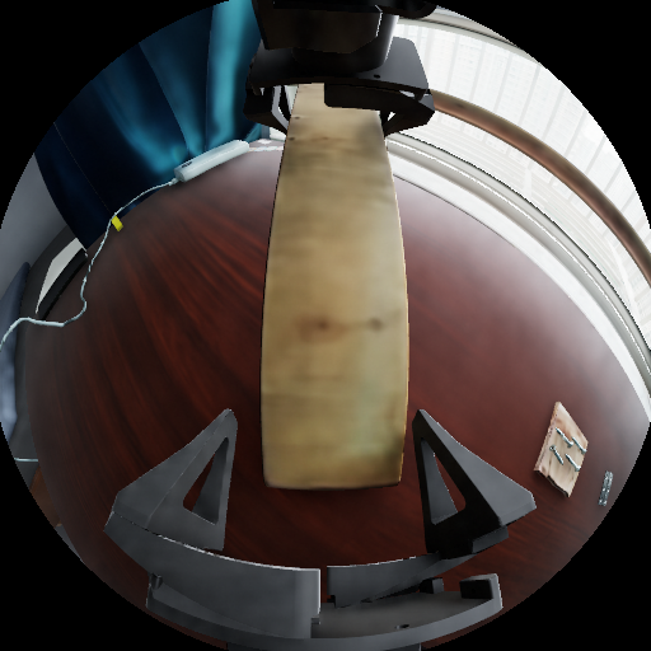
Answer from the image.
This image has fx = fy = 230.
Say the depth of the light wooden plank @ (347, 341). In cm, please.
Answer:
roughly 11.9 centimetres
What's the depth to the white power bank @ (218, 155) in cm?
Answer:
roughly 33.1 centimetres
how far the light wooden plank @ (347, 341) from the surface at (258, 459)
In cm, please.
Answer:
roughly 10.5 centimetres
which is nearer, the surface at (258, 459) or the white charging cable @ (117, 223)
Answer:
the surface at (258, 459)
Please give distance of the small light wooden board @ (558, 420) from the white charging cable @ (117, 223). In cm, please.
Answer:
roughly 67.4 centimetres
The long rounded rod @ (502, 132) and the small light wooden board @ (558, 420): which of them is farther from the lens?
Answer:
the long rounded rod
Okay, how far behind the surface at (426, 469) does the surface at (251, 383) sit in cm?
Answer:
roughly 7.1 centimetres
